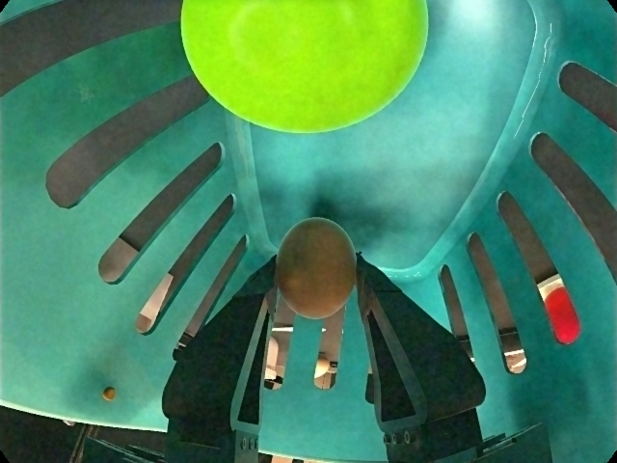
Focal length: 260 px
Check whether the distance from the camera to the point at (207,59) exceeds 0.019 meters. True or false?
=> true
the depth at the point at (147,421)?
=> approx. 0.085 meters
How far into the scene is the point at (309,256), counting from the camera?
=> approx. 0.095 meters
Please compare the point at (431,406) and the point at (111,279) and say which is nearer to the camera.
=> the point at (431,406)
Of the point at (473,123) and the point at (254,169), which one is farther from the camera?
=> the point at (254,169)
